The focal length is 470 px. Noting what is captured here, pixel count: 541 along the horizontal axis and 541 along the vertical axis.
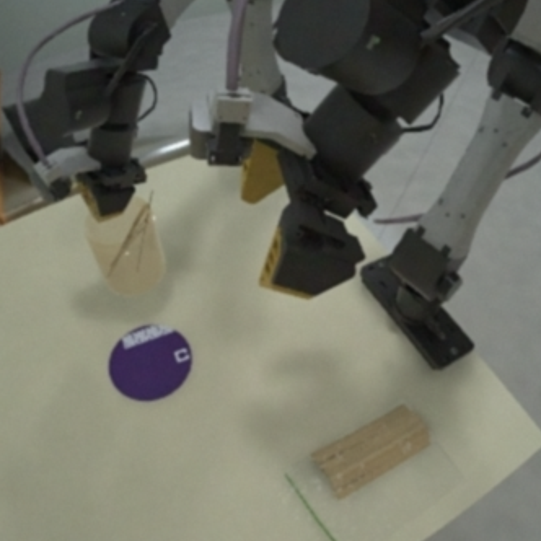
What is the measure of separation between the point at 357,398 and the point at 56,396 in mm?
408

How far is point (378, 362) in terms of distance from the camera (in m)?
0.615

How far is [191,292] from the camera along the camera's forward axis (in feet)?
2.290

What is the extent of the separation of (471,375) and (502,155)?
309 mm

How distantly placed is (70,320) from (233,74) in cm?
53.3

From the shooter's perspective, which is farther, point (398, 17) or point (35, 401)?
point (35, 401)

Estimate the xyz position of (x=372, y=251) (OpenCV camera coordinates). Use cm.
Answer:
(16.5, -3.1, 74.8)

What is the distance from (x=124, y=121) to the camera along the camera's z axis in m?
0.508

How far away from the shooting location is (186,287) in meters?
0.704

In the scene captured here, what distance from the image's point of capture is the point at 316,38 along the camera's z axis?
0.210 meters

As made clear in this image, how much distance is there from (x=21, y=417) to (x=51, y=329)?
144mm

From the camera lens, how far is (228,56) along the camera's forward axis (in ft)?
0.825

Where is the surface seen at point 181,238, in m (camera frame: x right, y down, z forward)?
(-0.148, -0.053, 0.772)

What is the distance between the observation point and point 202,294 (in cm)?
69.6

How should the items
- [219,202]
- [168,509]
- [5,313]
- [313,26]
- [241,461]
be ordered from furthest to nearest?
[219,202]
[5,313]
[241,461]
[168,509]
[313,26]

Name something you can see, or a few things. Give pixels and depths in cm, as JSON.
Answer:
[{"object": "purple round sticker", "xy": [134, 365], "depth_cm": 61.4}, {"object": "clear zip bag", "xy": [338, 504], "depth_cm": 48.3}]

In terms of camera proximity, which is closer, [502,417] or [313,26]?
[313,26]

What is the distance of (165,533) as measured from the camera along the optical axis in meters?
0.471
